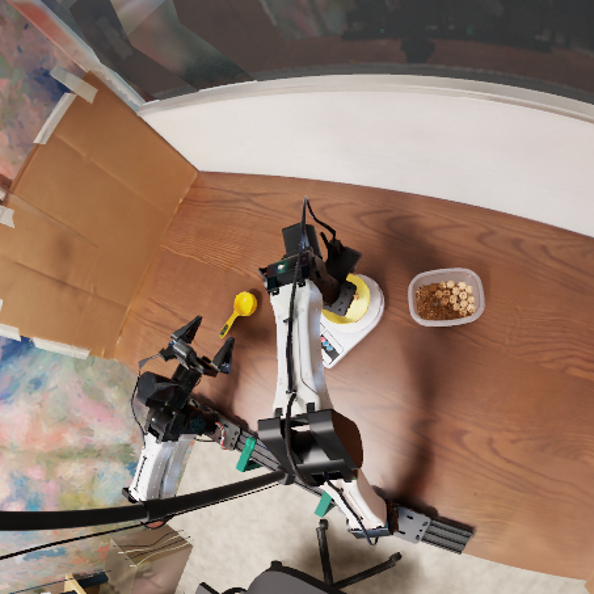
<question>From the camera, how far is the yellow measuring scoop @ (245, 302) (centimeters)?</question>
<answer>94.2 cm</answer>
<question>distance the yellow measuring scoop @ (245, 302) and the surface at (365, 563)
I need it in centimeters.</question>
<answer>130.4 cm</answer>
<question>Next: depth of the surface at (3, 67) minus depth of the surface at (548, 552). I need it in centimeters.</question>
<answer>7.4 cm</answer>
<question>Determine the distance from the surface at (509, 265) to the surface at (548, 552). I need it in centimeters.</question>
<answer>69.0 cm</answer>
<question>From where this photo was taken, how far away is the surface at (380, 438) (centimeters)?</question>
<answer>69.1 cm</answer>
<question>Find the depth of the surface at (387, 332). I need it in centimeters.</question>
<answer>76.2 cm</answer>
